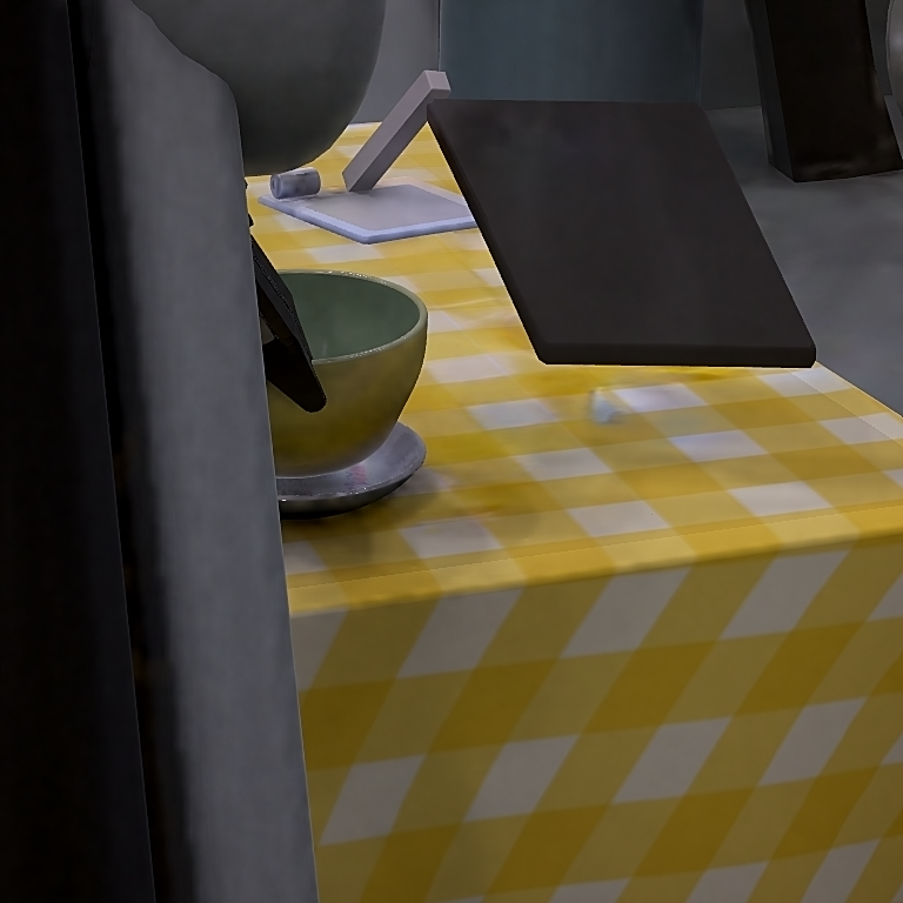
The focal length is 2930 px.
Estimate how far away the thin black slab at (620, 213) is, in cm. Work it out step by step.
Physical size ≈ 9.5 cm
Edges: (619, 365), (622, 101)
Size in the image = √((622 − 619)² + (365 − 101)²) = 264 px
Distance from the camera = focal length × physical size / size in the image = 2930 × 9.5 / 264 = 105.4 cm
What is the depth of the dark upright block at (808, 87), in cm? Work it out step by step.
Physical size ≈ 11.4 cm
Edges: (759, 95), (878, 76)
Size in the image = √((878 − 759)² + (95 − 76)²) = 121 px
Distance from the camera = focal length × physical size / size in the image = 2930 × 11.4 / 121 = 276.0 cm
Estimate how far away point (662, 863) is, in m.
1.015
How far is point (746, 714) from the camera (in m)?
1.008
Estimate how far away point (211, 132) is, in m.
0.529
